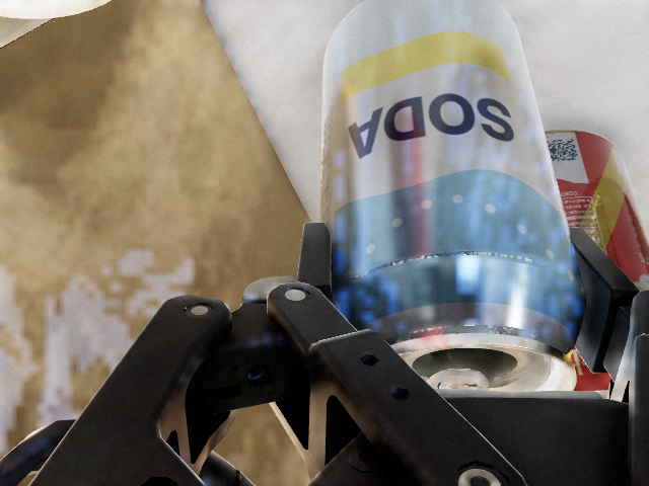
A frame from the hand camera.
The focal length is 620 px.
For my depth test, please say which of point 225,257 and point 49,271 is the farther object. Answer in a sentence. Answer: For point 225,257 versus point 49,271, the deeper object is point 225,257.
How far is point 538,440 from me, looking through this camera in cm? Answer in a sentence. Answer: In camera coordinates, point 538,440 has a depth of 9 cm.
What distance is point 258,216 from the camera at in cm? Answer in a sentence. Answer: Point 258,216 appears at a camera distance of 29 cm.
Camera distance of point 249,268 in cm? Answer in a sentence. Answer: The distance between the lens and point 249,268 is 28 cm.
Say which is nearer to the lens: point 377,304 or point 259,155. Answer in a sentence. Answer: Comparing point 377,304 and point 259,155, the smaller distance from the camera belongs to point 377,304.
Please estimate how far point 225,257 lies from point 259,155. I need it in cm. Answer in a sentence. Answer: The Euclidean distance from point 225,257 to point 259,155 measures 5 cm.
